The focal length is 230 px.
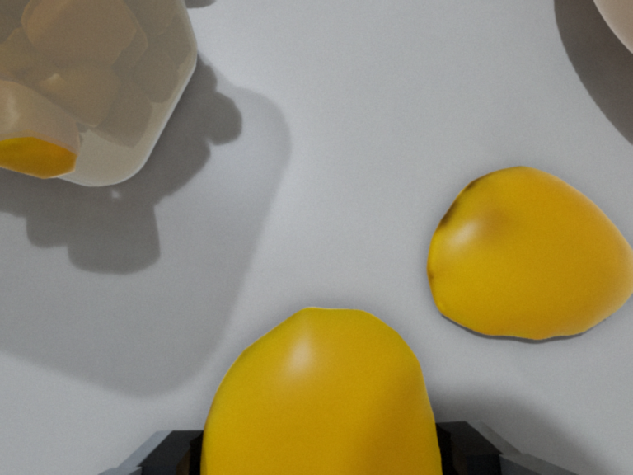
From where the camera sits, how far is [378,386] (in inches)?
2.57

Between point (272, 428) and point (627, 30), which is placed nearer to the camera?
point (272, 428)

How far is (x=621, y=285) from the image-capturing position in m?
0.088

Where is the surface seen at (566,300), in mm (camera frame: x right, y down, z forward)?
(92, 23, 84)

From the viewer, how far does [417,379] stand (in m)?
0.071

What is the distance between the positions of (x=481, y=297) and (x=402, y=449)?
0.195 feet

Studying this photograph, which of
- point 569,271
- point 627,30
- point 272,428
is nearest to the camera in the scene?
point 272,428

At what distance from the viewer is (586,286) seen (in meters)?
0.084

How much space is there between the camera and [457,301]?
9.1 centimetres

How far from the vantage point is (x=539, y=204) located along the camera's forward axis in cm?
9.1

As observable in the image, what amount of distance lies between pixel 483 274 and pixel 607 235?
0.052m

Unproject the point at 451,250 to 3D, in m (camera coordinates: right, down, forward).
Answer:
(0.056, 0.005, 0.094)

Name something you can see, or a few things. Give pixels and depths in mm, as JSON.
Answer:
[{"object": "yellow mango", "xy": [516, 269], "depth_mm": 85}]

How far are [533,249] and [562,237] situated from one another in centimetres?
1.2

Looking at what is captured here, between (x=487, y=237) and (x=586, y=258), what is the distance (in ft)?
0.113

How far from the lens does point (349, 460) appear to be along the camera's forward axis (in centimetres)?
5.8

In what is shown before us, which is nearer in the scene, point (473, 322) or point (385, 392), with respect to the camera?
point (385, 392)

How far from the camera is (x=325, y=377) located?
65 mm
